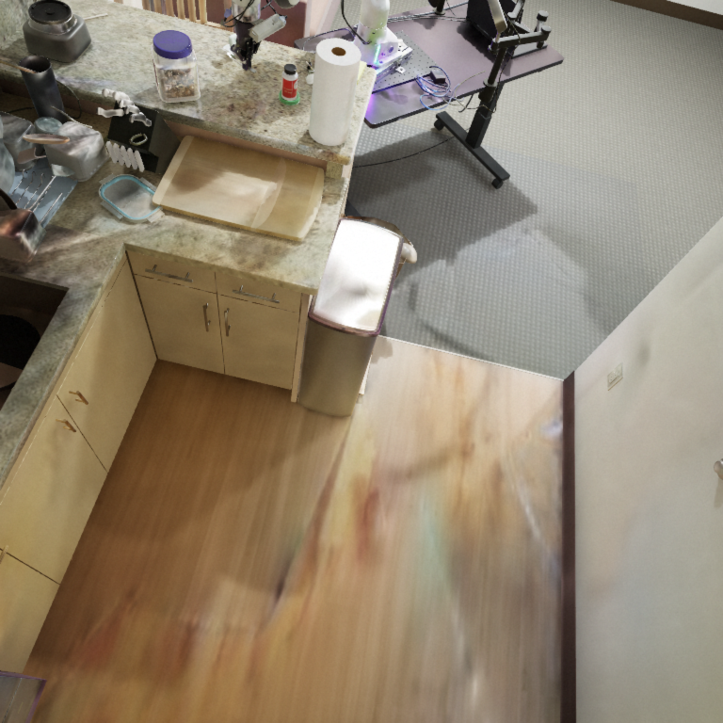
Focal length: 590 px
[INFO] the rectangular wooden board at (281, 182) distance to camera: 6.3 ft
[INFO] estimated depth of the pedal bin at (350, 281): 6.7 ft
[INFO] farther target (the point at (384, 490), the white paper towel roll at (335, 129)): the point at (384, 490)
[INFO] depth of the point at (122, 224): 5.8 ft
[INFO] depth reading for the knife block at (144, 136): 5.6 ft
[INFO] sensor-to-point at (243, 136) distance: 6.2 ft
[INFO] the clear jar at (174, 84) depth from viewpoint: 6.0 ft
